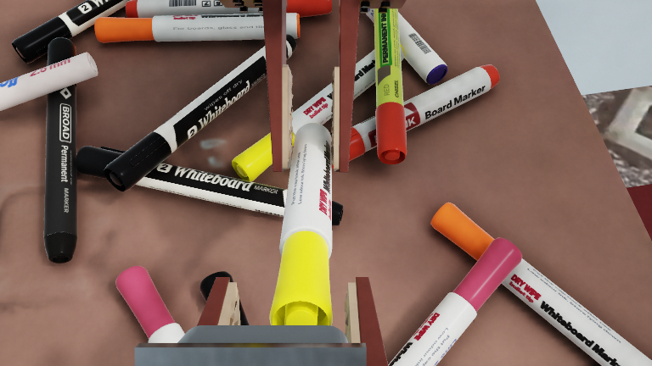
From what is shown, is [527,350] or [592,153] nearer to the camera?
[527,350]

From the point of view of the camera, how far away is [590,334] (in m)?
0.289

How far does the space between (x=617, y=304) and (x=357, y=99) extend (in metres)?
0.183

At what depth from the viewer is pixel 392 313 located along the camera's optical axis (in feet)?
1.019

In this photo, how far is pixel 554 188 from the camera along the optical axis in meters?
0.349

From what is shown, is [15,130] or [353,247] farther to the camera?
[15,130]

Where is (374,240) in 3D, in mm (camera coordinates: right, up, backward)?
(26, -30, -333)

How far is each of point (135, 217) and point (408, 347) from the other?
0.533ft

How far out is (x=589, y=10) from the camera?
3.790ft

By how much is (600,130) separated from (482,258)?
115.7cm

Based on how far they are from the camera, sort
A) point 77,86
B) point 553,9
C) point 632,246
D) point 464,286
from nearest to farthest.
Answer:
point 464,286 → point 632,246 → point 77,86 → point 553,9

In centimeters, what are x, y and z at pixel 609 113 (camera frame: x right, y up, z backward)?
(61.0, 14.9, -134.9)

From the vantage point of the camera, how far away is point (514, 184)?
351mm

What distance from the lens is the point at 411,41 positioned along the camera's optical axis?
15.25 inches

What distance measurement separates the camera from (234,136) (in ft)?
1.211

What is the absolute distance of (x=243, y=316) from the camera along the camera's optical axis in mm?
297

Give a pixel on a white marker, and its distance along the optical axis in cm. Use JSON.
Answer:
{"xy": [442, 325], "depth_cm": 28.1}
